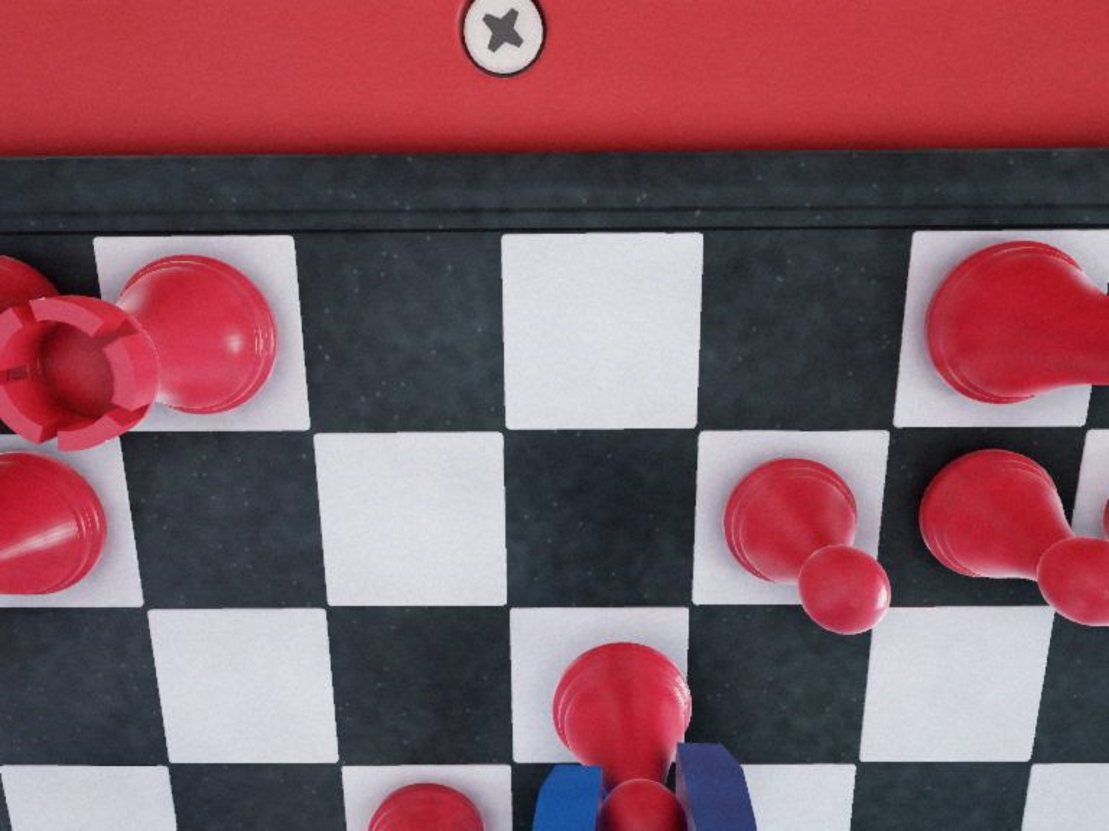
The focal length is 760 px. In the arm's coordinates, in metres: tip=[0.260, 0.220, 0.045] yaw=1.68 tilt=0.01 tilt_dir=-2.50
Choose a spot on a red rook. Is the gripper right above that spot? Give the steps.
Red rook: at (215, 312)
Going straight down, the gripper lands at: (520, 669)
Gap right in the image ≈ -0.029 m
Gap up in the image ≈ 0.043 m
Image right, in the arm's axes = (cos(yaw), sin(yaw)) = (cos(1.68), sin(1.68)) = (-0.109, 0.994)
Image up, in the arm's axes = (-sin(yaw), cos(yaw)) = (-0.994, -0.109)
Move = gap right × image right + gap up × image up = -0.029 × (-0.109, 0.994) + 0.043 × (-0.994, -0.109) = (-0.040, -0.034) m
Goal = tip + move = (0.260, 0.220) + (-0.040, -0.034) = (0.220, 0.186) m
Distance to move = √((-0.040)² + (-0.034)²) = 0.052 m
Lined up (within 0.02 m)? 0.052 ≥ 0.02, so no
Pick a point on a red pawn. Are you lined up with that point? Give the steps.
Red pawn: at (766, 521)
Going straight down, the gripper lands at: (520, 669)
Gap right in the image ≈ 0.027 m
Gap up in the image ≈ 0.022 m
Image right, in the arm's axes = (cos(yaw), sin(yaw)) = (cos(1.68), sin(1.68)) = (-0.109, 0.994)
Image up, in the arm's axes = (-sin(yaw), cos(yaw)) = (-0.994, -0.109)
Move = gap right × image right + gap up × image up = 0.027 × (-0.109, 0.994) + 0.022 × (-0.994, -0.109) = (-0.025, 0.024) m
Goal = tip + move = (0.260, 0.220) + (-0.025, 0.024) = (0.235, 0.244) m
Distance to move = √((-0.025)² + 0.024²) = 0.035 m
Lined up (within 0.02 m)? 0.035 ≥ 0.02, so no
